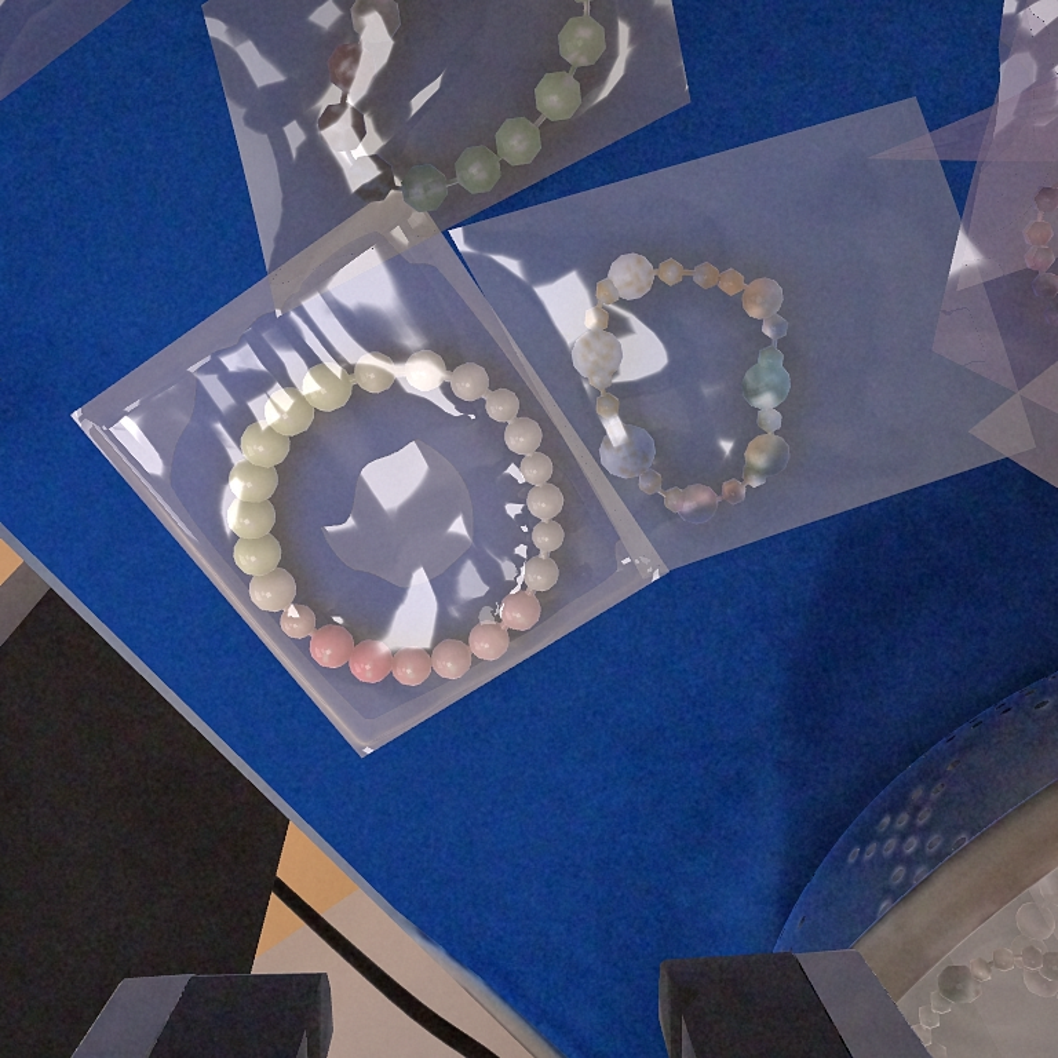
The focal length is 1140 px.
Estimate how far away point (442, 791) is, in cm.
24.2
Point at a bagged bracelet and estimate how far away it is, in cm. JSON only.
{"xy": [1020, 117], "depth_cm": 17.8}
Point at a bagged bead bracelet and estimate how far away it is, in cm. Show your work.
Pixel: (650, 294)
Endpoints: (552, 402), (948, 270)
Apparent span = √((948 − 552)² + (402 − 270)²) = 417 px
Actual span ≈ 7.4 cm
Distance = focal length × actual span ÷ apparent span = 1140 × 7.4 ÷ 417 = 20.2 cm
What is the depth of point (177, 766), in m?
0.448
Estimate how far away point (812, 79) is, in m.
0.193
